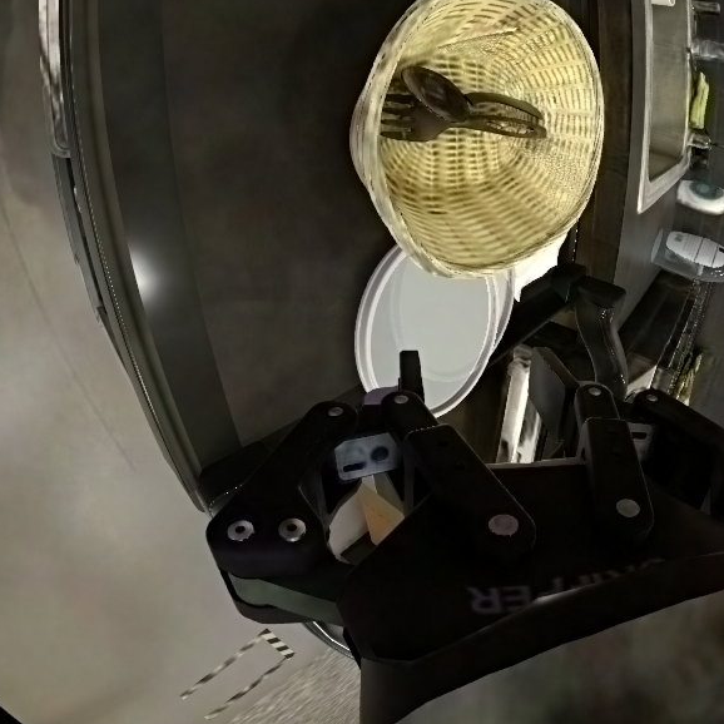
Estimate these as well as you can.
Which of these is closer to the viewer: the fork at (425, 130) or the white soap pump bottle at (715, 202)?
fork

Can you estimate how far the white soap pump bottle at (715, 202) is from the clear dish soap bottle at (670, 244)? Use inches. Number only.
7.0

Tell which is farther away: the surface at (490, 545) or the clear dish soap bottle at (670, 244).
clear dish soap bottle at (670, 244)

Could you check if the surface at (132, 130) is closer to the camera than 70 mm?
no

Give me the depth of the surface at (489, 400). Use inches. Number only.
27.0

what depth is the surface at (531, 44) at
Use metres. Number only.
0.205

